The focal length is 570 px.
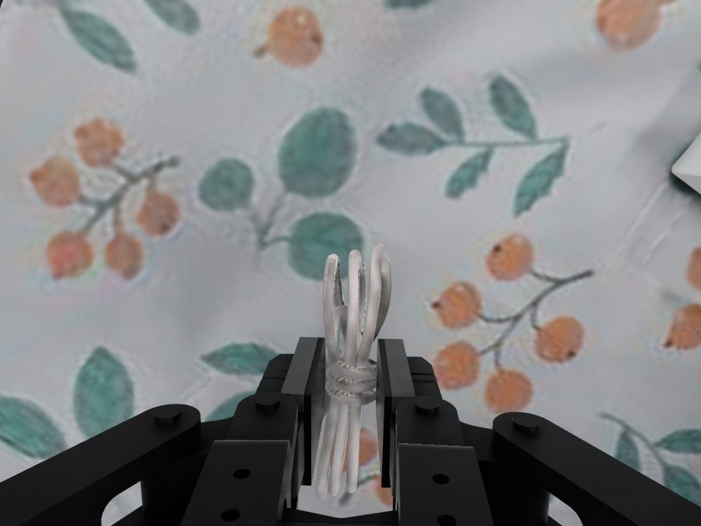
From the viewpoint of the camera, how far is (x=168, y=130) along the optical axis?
22.1 cm

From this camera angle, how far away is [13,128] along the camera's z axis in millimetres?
220

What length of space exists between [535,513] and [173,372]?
0.586 ft

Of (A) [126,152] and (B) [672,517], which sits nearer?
(B) [672,517]

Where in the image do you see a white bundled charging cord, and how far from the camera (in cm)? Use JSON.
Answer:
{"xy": [339, 387], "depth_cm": 15.3}

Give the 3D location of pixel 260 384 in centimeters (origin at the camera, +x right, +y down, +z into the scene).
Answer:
(-2.1, 2.9, 13.3)

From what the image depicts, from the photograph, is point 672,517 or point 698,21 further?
point 698,21

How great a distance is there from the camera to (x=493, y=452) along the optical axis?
0.106 m

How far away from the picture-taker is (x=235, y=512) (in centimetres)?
7.5

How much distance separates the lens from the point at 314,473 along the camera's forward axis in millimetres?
254

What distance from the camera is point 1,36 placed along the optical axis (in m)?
0.213

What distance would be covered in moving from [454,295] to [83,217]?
0.154 meters

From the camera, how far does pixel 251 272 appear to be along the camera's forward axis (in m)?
0.234

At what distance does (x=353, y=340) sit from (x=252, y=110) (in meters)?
0.111

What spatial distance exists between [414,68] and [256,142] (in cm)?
6.7

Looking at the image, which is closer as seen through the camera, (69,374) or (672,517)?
(672,517)

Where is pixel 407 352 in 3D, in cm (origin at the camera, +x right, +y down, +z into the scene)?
(2.4, 3.8, 24.0)

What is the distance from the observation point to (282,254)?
0.232 metres
